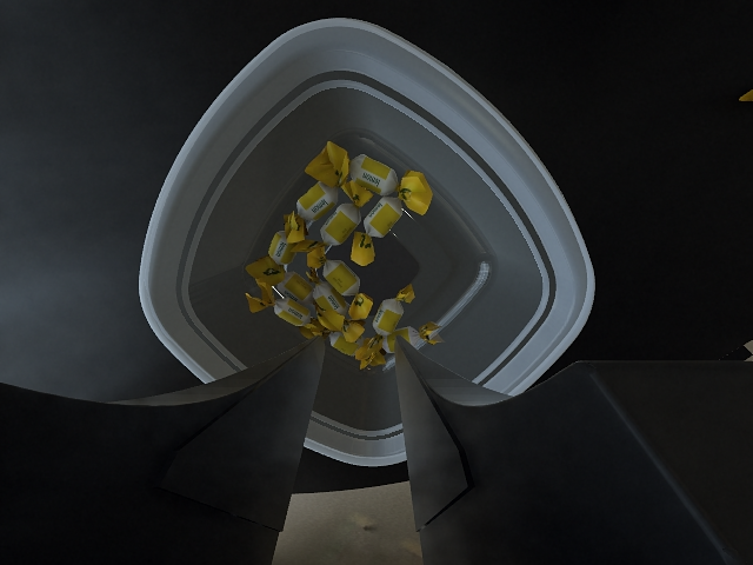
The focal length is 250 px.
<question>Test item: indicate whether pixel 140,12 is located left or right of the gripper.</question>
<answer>left</answer>
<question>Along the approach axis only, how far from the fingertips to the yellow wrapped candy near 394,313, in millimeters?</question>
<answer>around 29 mm</answer>
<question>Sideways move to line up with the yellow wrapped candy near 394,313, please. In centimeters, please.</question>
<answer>2.0 cm right</answer>
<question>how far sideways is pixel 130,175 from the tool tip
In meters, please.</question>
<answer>0.142 m left</answer>
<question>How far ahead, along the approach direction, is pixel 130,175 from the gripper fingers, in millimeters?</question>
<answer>around 81 mm</answer>
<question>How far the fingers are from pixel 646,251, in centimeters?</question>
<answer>around 18.0 cm</answer>
